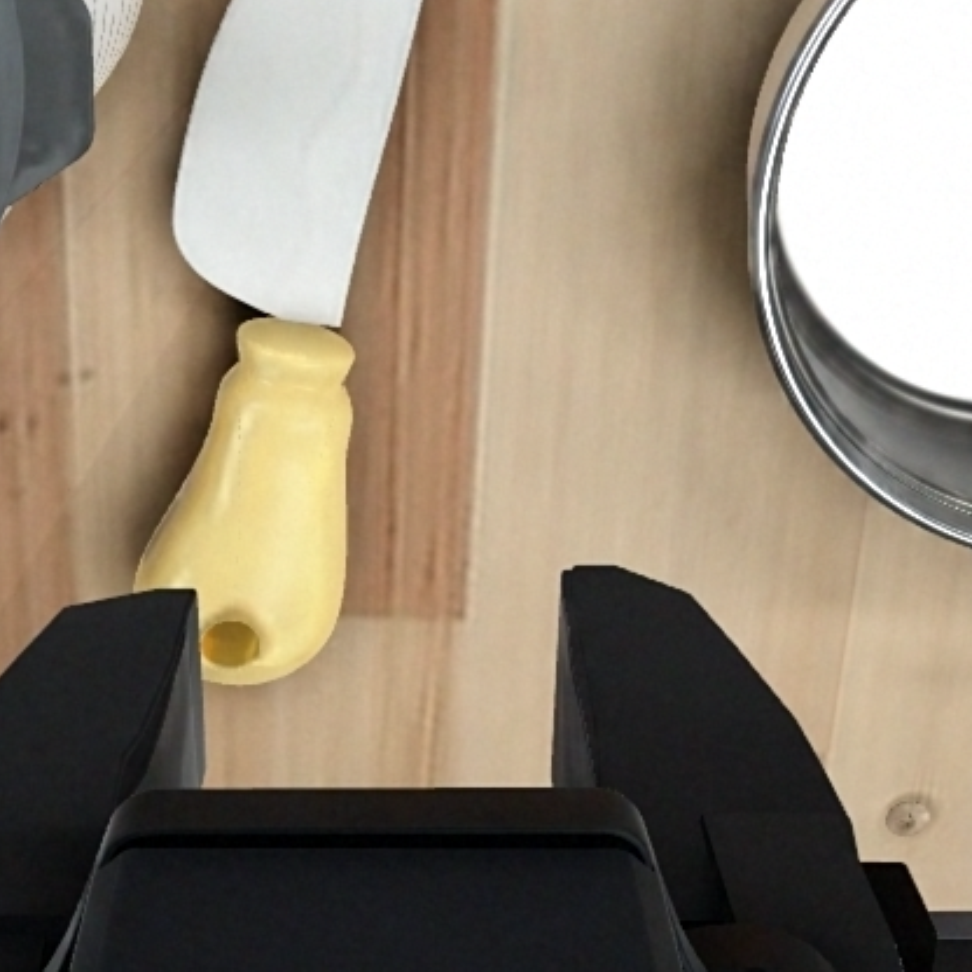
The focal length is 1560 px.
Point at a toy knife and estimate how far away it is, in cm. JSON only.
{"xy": [255, 480], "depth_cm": 21.5}
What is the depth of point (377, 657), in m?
0.244
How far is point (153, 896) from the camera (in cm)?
7.4
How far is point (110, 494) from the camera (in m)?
0.234
